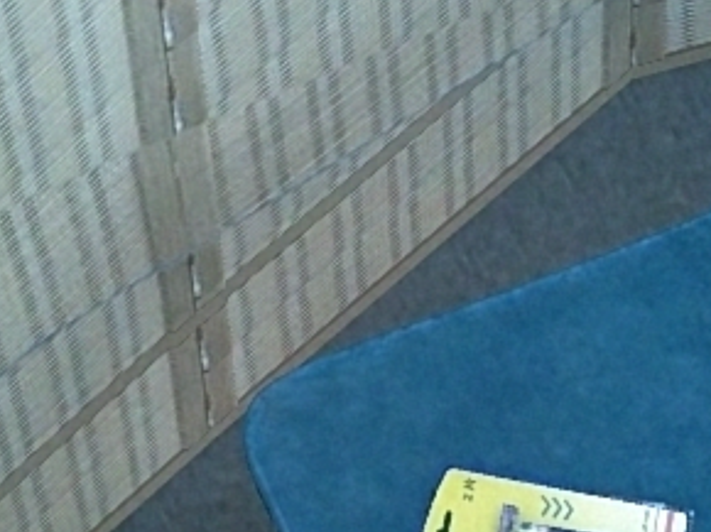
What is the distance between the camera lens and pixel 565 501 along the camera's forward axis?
4.312 meters

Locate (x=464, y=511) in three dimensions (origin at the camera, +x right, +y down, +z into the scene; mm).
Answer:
(81, 183, 4311)

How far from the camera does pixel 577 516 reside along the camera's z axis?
4.307 meters

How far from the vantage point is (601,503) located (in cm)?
431.0

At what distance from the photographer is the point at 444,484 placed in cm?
432.0

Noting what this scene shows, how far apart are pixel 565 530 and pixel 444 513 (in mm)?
92

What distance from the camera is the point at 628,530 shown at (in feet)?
14.112

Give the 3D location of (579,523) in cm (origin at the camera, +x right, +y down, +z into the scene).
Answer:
(16.7, 19.2, 430.5)

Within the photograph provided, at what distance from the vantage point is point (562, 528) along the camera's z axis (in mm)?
4304

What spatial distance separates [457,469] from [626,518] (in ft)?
0.433

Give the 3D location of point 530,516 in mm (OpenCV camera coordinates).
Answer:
(131, 187, 4308)

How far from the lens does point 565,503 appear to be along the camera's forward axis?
4311 millimetres

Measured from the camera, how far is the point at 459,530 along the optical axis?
14.127 feet

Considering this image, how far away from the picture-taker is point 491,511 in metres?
4.311
